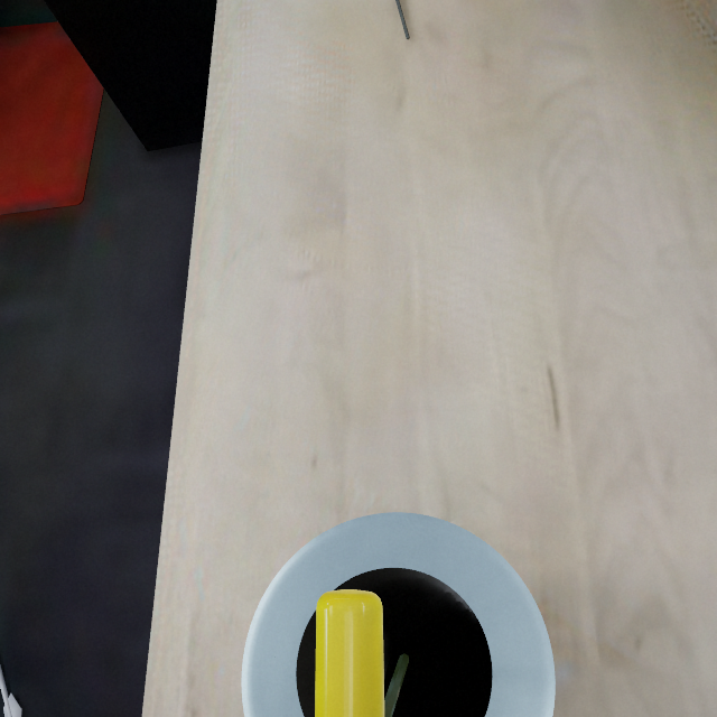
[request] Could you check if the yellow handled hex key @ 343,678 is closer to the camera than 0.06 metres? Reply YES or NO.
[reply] NO
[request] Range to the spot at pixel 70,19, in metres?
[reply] 1.475
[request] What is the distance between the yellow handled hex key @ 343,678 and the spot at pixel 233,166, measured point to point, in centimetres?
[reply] 47.3
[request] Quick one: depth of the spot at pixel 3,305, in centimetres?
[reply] 170.8
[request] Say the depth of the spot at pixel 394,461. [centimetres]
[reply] 43.8
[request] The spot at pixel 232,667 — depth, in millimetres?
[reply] 409
